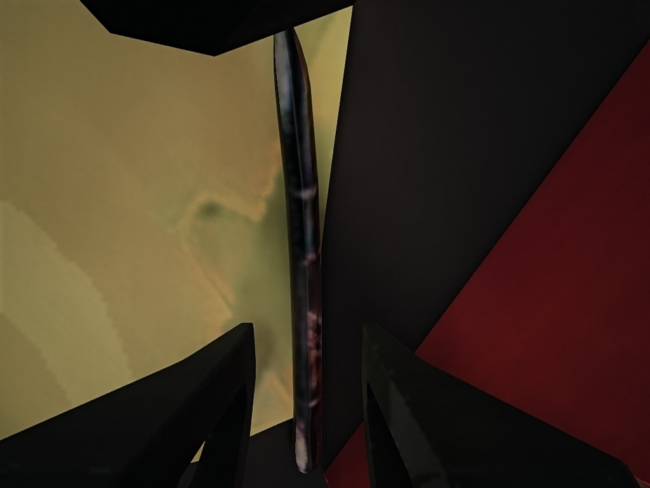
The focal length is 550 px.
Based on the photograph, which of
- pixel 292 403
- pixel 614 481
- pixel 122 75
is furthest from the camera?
pixel 292 403

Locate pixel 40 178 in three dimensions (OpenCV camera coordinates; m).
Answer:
(-0.067, -0.015, 0.130)

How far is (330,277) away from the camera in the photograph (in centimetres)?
15.3

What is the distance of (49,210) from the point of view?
0.439 ft

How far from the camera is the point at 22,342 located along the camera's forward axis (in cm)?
14.4

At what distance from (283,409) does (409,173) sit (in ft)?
0.258

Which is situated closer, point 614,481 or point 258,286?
point 614,481

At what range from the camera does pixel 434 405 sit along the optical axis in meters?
0.072

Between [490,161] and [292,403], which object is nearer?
[490,161]

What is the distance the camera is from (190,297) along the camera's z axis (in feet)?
0.483

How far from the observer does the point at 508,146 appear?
0.140 meters

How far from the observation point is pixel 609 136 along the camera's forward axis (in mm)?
129

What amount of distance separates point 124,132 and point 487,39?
0.087 meters

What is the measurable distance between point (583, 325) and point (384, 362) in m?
0.051

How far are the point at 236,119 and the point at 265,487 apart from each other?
0.123m

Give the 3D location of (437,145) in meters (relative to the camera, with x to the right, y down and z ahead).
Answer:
(0.028, -0.025, 0.139)

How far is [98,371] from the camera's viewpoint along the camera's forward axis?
0.153m
